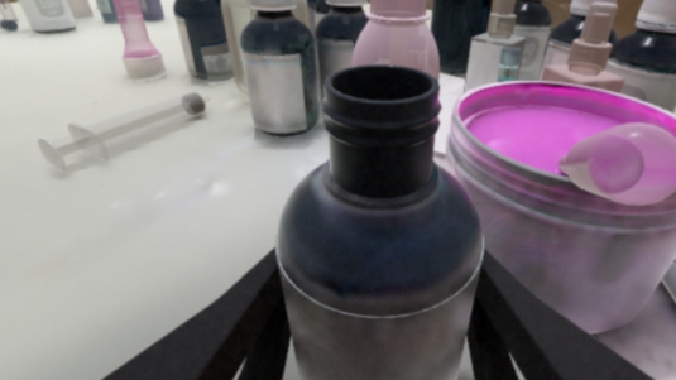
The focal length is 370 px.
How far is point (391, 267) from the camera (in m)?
0.067
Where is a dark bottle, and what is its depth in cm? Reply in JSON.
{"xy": [389, 298], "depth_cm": 6.7}
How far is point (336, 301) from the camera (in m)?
0.068
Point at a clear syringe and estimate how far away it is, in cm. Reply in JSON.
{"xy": [62, 148], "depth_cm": 21.3}
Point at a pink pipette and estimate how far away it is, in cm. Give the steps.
Location: (632, 164)
Edges: (609, 128), (640, 204)
Span in the image = √((640 - 609)² + (204 - 128)²) = 82 px
Actual span ≈ 1.3 cm
Distance = focal length × actual span / span in the image = 370 × 1.3 / 82 = 5.9 cm
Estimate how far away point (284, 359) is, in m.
0.095
